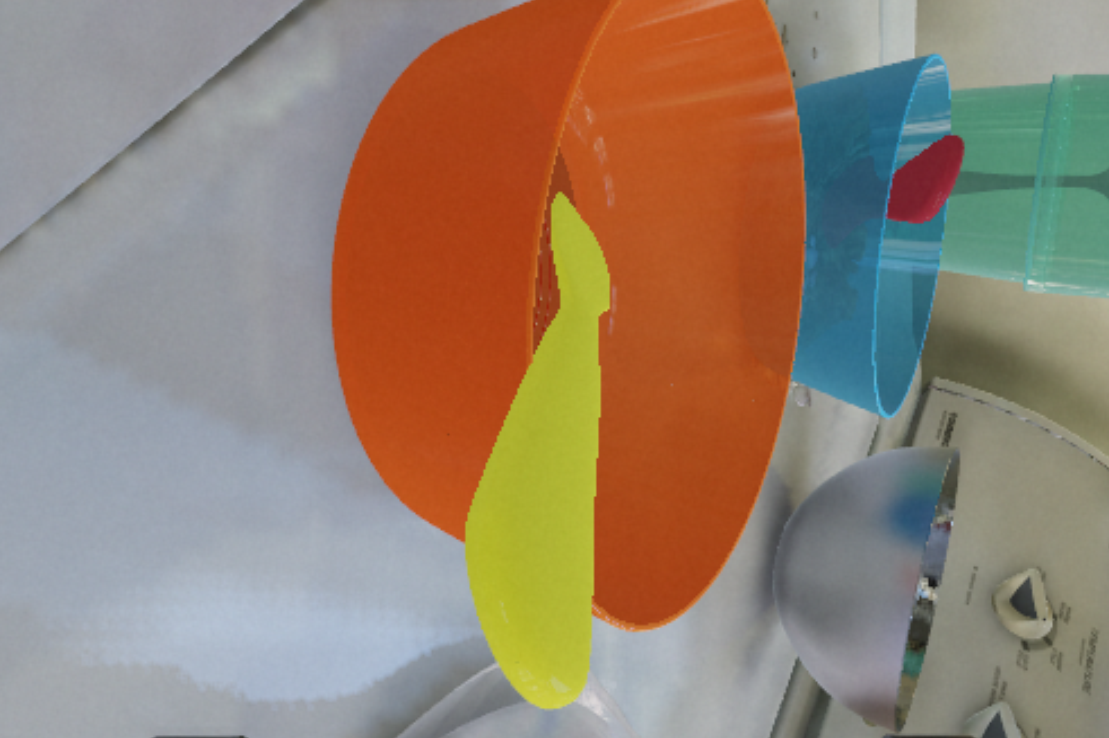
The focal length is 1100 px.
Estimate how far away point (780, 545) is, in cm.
46.1
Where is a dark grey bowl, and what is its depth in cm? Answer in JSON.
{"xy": [879, 540], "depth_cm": 41.2}
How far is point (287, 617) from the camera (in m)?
0.185
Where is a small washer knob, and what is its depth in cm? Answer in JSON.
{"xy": [1026, 587], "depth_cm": 64.4}
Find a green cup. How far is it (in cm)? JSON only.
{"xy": [1087, 208], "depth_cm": 39.4}
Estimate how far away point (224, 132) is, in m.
0.160
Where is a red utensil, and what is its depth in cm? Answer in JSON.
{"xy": [915, 177], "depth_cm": 28.2}
